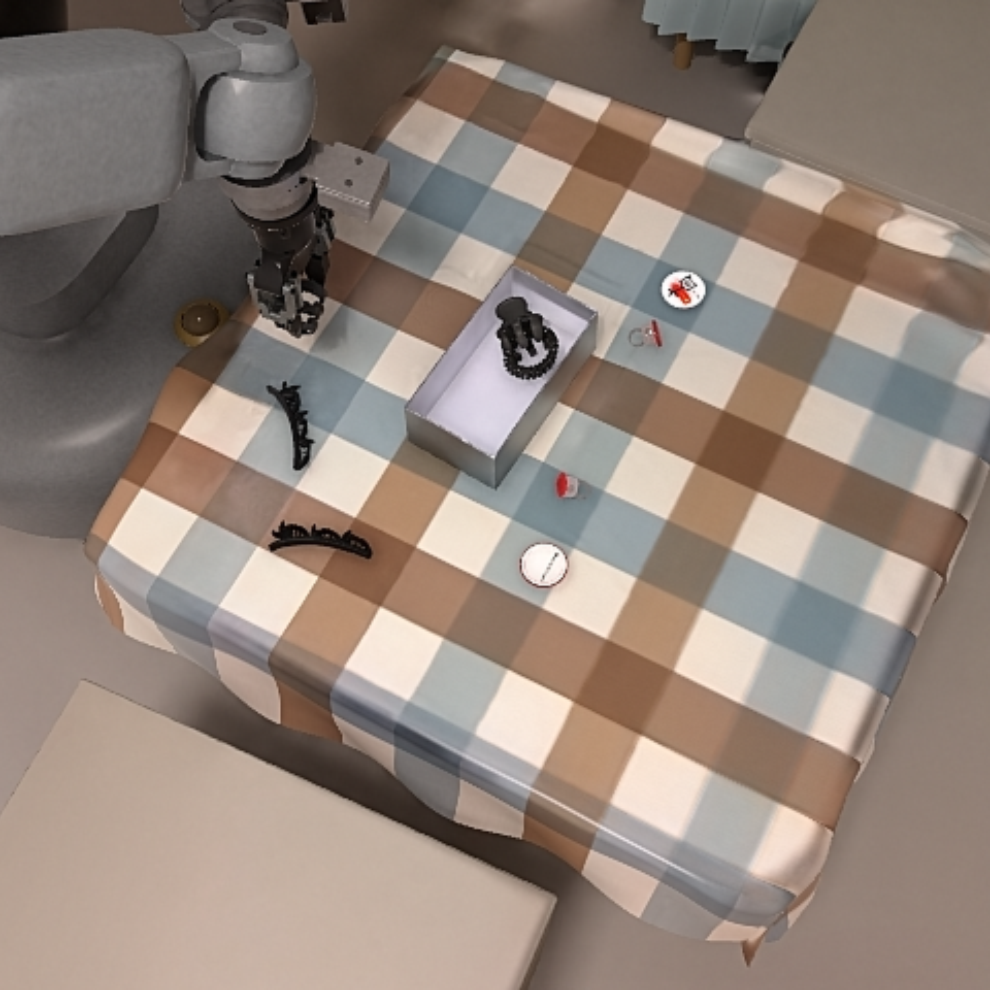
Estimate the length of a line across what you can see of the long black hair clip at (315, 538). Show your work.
Real size: about 8.7 cm
Edges: (272, 535), (367, 542)
Size in the image = sqrt((367 - 272)^2 + (542 - 535)^2) = 95 px
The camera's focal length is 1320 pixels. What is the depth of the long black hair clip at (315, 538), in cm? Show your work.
Distance = focal length * real size / size in the image = 1320 * 8.7 / 95 = 120.9 cm
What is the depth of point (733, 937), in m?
1.191
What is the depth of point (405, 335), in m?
1.308
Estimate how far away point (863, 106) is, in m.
1.376
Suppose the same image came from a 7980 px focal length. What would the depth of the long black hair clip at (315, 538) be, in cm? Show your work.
Distance = focal length * real size / size in the image = 7980 * 8.7 / 95 = 730.8 cm
